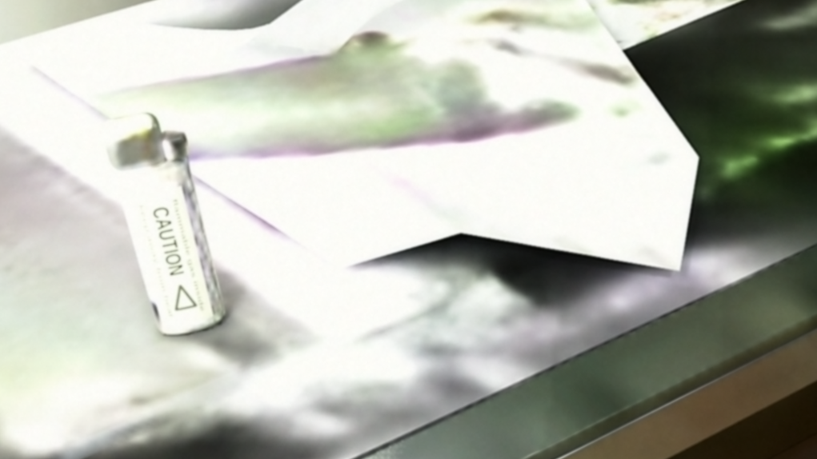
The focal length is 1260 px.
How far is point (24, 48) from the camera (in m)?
0.59
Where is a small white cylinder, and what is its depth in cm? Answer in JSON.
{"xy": [167, 241], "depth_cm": 39.8}
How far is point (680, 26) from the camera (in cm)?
57.6
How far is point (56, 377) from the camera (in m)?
0.41
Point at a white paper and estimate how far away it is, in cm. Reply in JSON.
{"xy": [470, 82], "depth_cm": 54.1}
